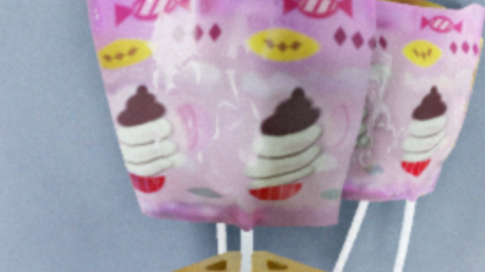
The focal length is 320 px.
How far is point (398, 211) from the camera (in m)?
0.11
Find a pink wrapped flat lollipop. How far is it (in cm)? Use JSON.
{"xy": [227, 39], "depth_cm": 5.8}
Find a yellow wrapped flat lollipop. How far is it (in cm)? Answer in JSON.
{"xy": [361, 211], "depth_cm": 10.4}
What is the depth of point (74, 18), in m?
0.09
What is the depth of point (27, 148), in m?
0.11
